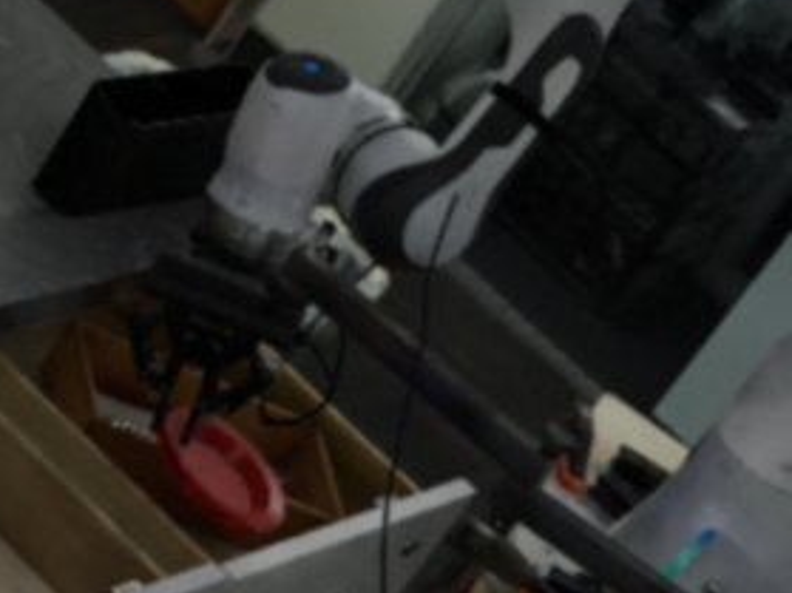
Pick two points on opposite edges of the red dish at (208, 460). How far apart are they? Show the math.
True size ~ 13.0 cm
Edges: (164, 417), (275, 527)
Size in pixels = sqrt((275 - 164)**2 + (527 - 417)**2) = 156 px
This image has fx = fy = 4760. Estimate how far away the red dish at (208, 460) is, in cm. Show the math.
Depth = focal length * true size / size in pixels = 4760 * 13.0 / 156 = 396.7 cm
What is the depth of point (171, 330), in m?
3.96
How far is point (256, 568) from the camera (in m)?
3.89
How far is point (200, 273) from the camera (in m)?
3.86
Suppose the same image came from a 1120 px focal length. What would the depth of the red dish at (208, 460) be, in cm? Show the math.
Depth = focal length * true size / size in pixels = 1120 * 13.0 / 156 = 93.3 cm
